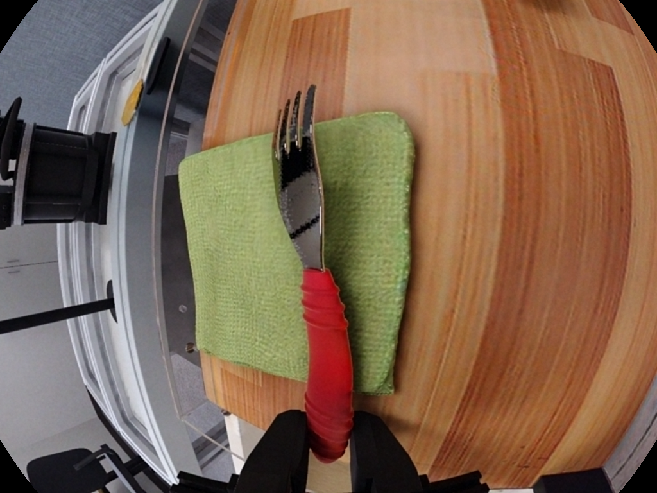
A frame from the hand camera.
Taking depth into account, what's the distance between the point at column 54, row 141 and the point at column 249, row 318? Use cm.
23.8 centimetres.
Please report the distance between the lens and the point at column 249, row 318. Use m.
0.102 metres.
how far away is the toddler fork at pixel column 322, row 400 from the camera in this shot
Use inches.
3.1 inches.
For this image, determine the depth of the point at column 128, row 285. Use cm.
17.8 centimetres.
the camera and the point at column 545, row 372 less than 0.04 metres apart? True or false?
False.
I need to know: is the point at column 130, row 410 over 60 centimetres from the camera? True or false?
False.
